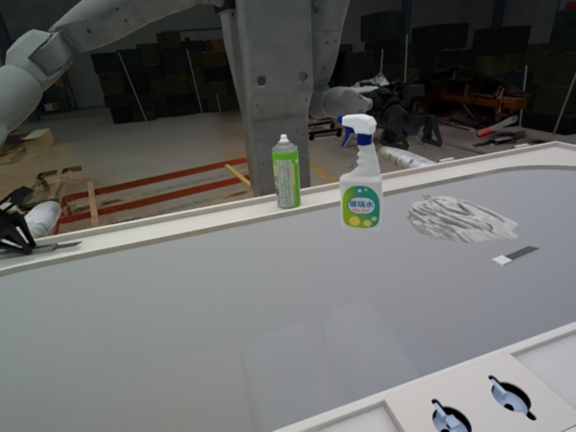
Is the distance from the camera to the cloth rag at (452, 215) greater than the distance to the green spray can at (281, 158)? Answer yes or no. no
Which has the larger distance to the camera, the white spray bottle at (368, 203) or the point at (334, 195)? point at (334, 195)
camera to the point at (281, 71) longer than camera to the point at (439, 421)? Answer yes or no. yes
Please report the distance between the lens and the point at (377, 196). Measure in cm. 72.5
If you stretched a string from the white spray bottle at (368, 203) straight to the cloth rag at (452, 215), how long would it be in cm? 17.8
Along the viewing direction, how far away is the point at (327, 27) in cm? 107.5
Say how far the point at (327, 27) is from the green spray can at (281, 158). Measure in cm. 53.1
